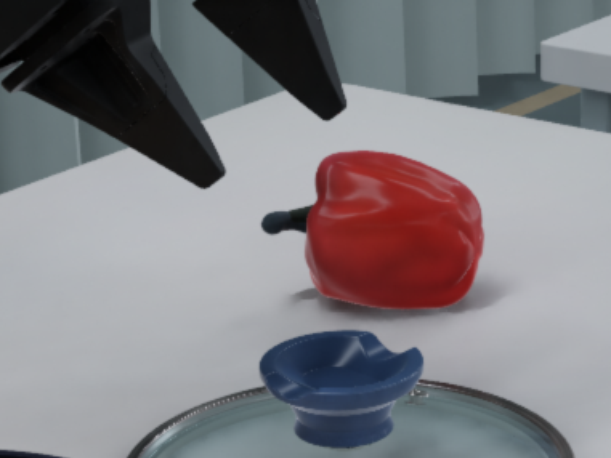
how far apart the red bell pepper at (360, 224) and the point at (437, 276)
In centimetres, please. Answer in JSON.

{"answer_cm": 4.2}

What's the z-distance of the red bell pepper at (360, 224) from the camera? In centimetres, please. Answer in JSON.

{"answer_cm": 101.7}

Farther one, the point at (481, 341) or the point at (39, 196)? Answer in JSON.

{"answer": "point at (39, 196)"}

